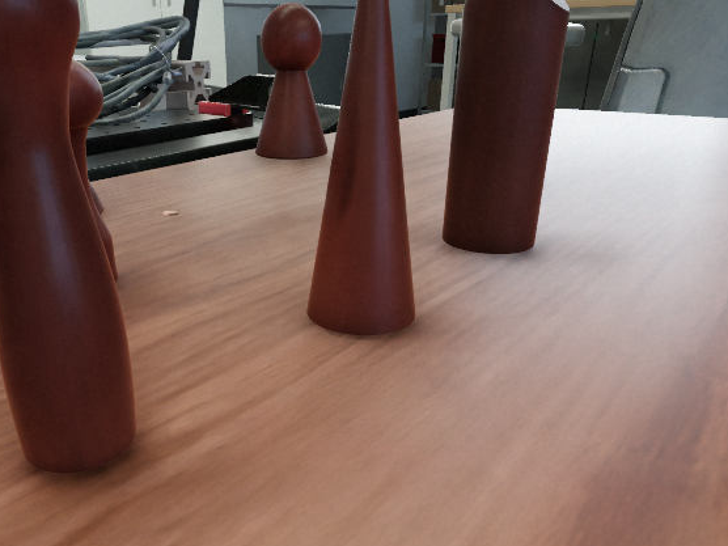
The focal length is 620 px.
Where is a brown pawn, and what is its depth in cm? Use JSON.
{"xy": [280, 130], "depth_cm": 31.6}
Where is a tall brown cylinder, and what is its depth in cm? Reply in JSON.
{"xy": [508, 34], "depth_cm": 15.6}
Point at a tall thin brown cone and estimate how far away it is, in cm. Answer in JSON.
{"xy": [371, 237], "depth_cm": 12.7}
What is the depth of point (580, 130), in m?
0.395
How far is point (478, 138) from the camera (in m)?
0.169
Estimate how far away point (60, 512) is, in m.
0.085
